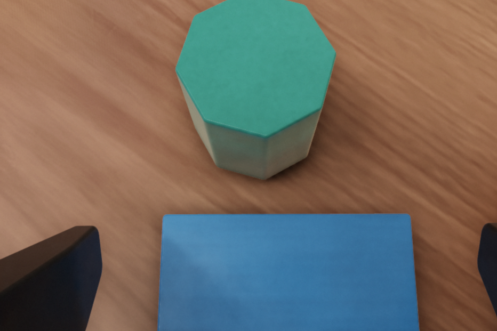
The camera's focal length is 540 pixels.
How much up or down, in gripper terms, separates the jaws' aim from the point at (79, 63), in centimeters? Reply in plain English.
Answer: It's 2.6 centimetres up.
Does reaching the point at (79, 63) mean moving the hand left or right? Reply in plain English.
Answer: Left.
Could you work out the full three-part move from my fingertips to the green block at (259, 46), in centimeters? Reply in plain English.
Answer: Approximately 0.6 centimetres to the left, 3.7 centimetres up and 3.0 centimetres forward.
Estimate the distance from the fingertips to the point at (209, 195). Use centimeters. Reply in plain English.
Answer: The fingertips are 5.4 centimetres from the point at (209, 195).
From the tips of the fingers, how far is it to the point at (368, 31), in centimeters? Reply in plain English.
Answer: About 9.2 centimetres from the point at (368, 31).
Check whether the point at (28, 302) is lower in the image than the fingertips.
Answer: Yes.
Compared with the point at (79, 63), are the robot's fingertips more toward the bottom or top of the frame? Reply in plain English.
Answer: The robot's fingertips are closer to the bottom edge than the point at (79, 63).
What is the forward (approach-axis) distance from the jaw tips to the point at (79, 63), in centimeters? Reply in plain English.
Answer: Something like 7.3 centimetres.
